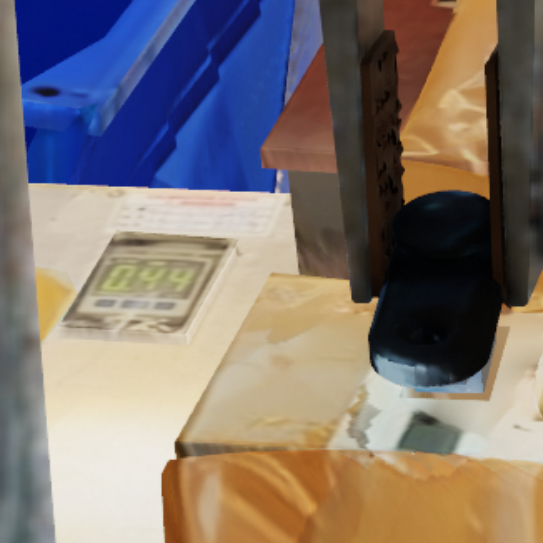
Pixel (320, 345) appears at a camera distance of 703 mm.
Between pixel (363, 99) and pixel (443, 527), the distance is 83 mm.
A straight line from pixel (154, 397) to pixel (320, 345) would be 113 mm long.
